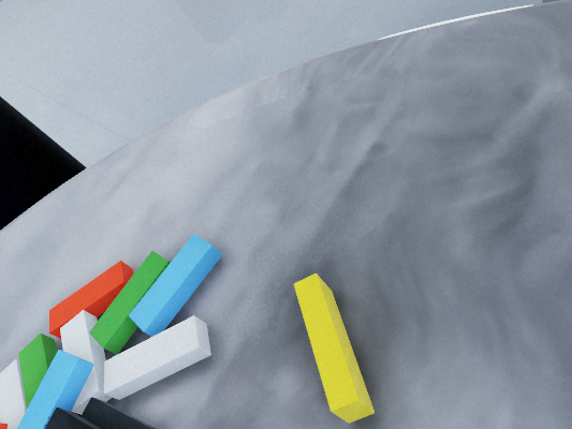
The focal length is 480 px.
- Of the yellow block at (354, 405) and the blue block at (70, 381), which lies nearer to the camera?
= yellow block
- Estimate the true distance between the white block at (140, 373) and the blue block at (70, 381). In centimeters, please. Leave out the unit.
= 3.3
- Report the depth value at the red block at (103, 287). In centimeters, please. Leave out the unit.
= 24.9
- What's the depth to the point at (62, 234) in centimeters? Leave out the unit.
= 31.6
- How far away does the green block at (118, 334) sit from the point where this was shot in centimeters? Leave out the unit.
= 22.9
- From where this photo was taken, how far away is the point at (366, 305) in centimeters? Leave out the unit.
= 18.7
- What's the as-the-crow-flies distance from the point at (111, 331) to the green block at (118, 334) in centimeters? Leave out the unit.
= 0.4
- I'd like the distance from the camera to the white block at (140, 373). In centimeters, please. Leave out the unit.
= 20.6
